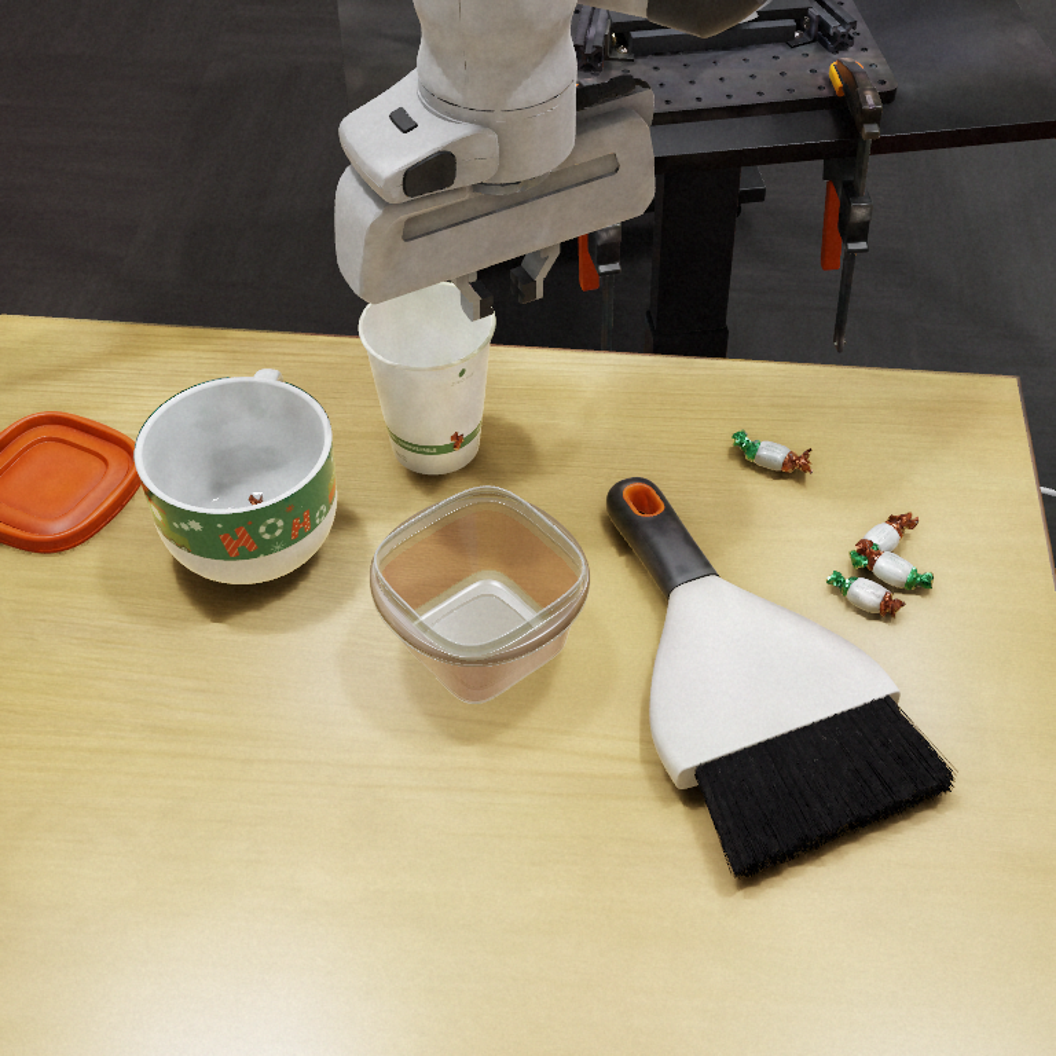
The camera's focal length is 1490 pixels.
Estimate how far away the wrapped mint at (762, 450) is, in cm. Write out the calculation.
Actual span ≈ 5.5 cm
Edges: (732, 442), (810, 464)
Span in the image = √((810 - 732)² + (464 - 442)²) = 81 px
Distance = focal length · actual span / span in the image = 1490 · 5.5 / 81 = 101.2 cm
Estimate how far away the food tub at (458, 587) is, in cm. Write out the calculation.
Actual span ≈ 12.0 cm
Edges: (415, 514), (553, 658)
Span in the image = √((553 - 415)² + (658 - 514)²) = 199 px
Distance = focal length · actual span / span in the image = 1490 · 12.0 / 199 = 89.8 cm
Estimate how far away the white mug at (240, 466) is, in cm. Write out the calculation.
Actual span ≈ 13.6 cm
Edges: (211, 379), (277, 577)
Span in the image = √((277 - 211)² + (577 - 379)²) = 209 px
Distance = focal length · actual span / span in the image = 1490 · 13.6 / 209 = 97.0 cm
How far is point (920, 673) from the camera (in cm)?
90.5
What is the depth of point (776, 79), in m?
1.224
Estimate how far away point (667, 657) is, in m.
0.885
